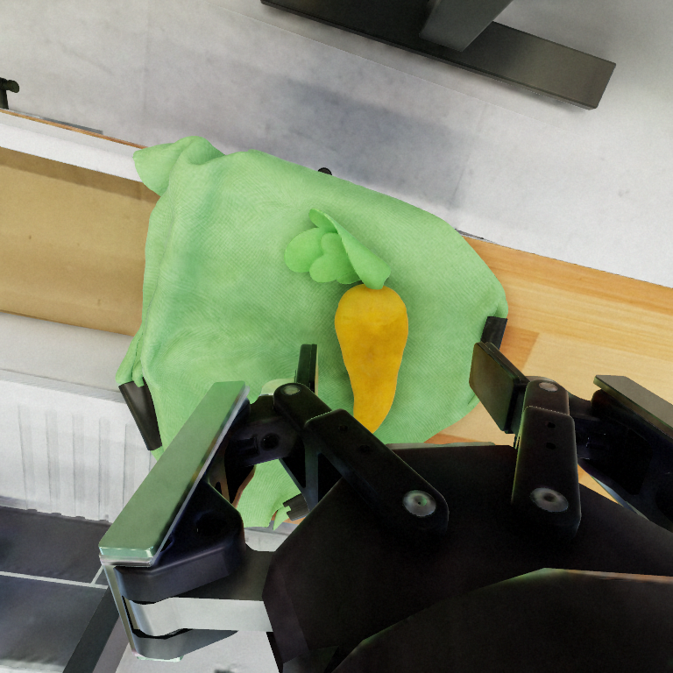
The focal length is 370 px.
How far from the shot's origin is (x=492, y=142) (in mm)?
717

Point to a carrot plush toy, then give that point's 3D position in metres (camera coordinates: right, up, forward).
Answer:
(375, 310), at (0.021, 0.014, 0.198)

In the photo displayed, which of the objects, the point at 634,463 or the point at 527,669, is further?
the point at 634,463

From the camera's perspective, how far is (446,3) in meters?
0.501

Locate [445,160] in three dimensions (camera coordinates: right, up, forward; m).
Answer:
(0.212, 0.341, 0.727)

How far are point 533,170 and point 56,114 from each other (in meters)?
0.905

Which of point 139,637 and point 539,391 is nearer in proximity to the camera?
point 139,637

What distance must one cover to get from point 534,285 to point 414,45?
0.605 metres

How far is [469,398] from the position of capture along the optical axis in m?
0.260

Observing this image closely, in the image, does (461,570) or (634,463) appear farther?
(634,463)

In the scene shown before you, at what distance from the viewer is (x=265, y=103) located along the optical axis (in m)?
0.686

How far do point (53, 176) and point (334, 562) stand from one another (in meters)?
0.340

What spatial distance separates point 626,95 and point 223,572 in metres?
0.969

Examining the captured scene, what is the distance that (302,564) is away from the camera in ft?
0.220

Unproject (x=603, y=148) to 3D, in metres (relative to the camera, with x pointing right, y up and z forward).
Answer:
(0.517, 0.364, 0.725)

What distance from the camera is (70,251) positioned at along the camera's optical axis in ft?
1.016

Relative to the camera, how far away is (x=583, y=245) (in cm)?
79.5

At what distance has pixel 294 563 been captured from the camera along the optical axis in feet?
0.221
